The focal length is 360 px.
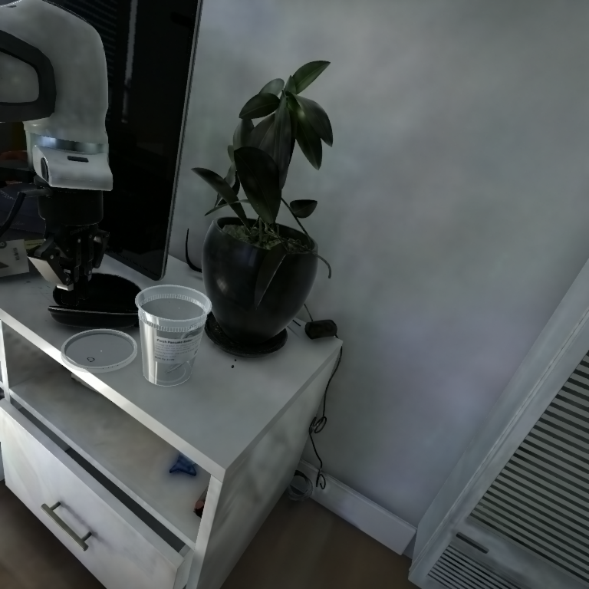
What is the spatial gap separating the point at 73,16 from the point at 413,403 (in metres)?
0.955

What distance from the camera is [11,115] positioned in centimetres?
37.1

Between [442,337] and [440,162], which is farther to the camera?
[442,337]

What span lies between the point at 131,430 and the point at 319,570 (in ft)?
2.174

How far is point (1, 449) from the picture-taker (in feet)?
2.663

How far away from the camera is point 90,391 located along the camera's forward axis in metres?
0.810

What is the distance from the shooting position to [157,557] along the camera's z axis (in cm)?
60.4

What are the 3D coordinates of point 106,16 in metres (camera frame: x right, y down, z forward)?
(-0.372, -0.552, 0.720)

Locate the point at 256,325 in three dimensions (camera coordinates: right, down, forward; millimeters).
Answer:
(-72, 59, 688)

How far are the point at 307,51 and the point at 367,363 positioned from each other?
750 mm

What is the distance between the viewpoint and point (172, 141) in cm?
72.6

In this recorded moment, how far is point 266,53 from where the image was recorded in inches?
32.80

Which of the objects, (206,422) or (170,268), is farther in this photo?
(170,268)

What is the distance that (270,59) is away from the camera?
2.734ft

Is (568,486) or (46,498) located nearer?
(568,486)

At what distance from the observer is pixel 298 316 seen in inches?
39.44

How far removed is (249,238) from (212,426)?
36.7cm
